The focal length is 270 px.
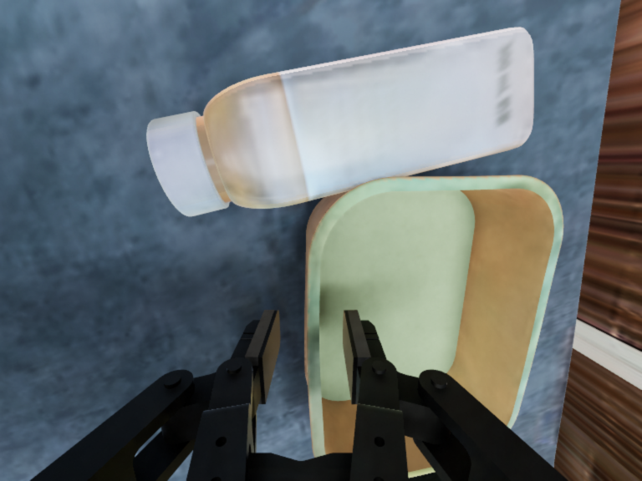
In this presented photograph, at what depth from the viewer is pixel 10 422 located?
15.9cm

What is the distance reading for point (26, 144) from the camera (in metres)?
0.125

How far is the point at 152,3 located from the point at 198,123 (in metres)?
0.067

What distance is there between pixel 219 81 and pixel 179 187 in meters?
0.066

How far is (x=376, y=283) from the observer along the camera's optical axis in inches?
6.89

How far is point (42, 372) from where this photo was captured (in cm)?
15.5

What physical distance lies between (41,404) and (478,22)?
12.84 inches

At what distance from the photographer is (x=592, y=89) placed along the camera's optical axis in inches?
6.69

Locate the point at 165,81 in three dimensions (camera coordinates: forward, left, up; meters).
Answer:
(0.129, 0.073, 0.075)

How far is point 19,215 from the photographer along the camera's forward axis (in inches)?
5.21

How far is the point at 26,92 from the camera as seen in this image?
120 millimetres

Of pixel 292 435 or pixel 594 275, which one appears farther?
pixel 594 275

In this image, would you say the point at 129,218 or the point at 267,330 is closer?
the point at 267,330

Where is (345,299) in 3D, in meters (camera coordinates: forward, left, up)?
(0.174, -0.016, -0.037)

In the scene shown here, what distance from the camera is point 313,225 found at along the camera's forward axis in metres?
0.140

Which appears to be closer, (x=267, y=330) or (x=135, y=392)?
(x=267, y=330)

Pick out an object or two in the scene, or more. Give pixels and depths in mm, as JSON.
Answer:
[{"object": "bottle", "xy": [412, 92], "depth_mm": 103}]

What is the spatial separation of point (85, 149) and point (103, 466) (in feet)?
0.431
